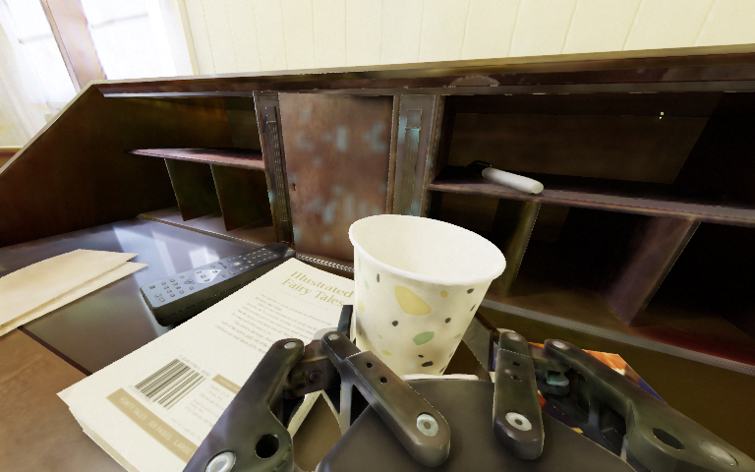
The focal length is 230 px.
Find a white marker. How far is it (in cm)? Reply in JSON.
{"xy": [529, 186], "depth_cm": 23.4}
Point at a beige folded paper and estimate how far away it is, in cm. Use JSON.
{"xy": [33, 284], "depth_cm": 26.9}
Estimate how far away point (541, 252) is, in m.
0.416
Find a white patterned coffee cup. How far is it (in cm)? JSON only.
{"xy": [429, 311], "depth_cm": 10.3}
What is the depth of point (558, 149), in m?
0.410
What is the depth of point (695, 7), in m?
0.330
